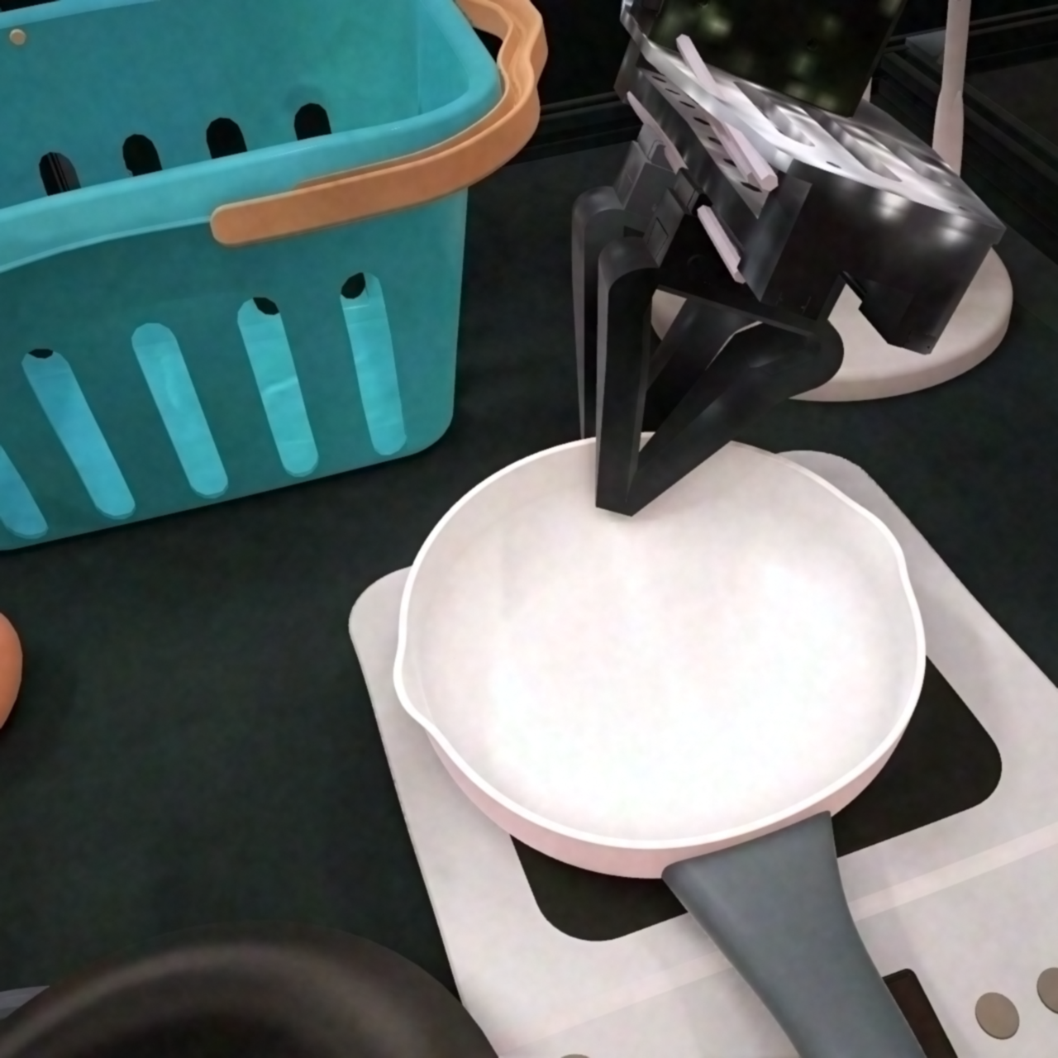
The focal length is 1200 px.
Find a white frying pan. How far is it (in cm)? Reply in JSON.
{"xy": [693, 683], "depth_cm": 28.7}
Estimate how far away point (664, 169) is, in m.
0.28
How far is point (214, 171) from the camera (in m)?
0.32
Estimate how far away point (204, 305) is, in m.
0.36
